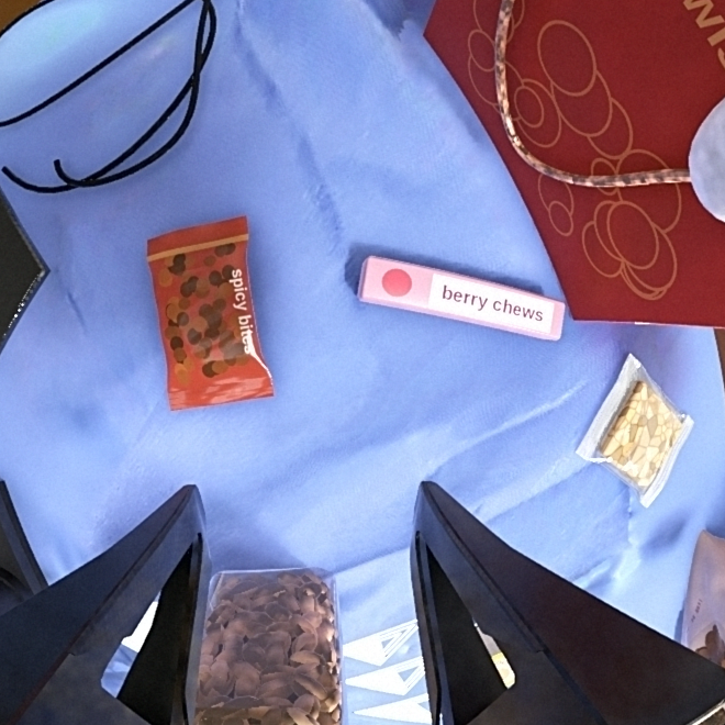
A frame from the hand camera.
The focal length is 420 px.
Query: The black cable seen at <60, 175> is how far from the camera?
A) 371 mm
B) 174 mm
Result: B)
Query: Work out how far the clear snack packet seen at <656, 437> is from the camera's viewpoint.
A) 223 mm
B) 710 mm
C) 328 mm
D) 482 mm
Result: A)
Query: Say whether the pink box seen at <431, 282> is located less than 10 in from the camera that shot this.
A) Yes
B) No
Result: A)
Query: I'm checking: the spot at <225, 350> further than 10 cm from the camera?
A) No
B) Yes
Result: B)
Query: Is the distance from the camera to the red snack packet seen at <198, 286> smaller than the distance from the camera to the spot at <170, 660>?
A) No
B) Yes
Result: A)
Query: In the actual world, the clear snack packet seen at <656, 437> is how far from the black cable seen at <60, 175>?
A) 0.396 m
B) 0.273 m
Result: A)
